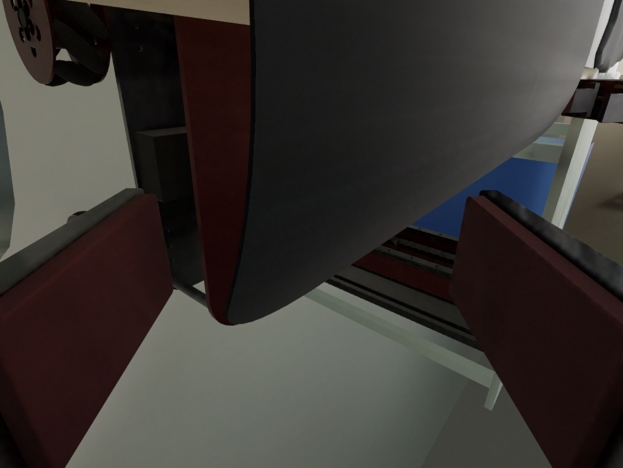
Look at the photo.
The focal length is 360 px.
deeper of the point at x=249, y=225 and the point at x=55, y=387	point at x=249, y=225
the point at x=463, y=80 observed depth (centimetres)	11
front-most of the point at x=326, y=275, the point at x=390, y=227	point at x=326, y=275
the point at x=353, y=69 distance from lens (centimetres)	7
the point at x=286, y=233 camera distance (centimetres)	8
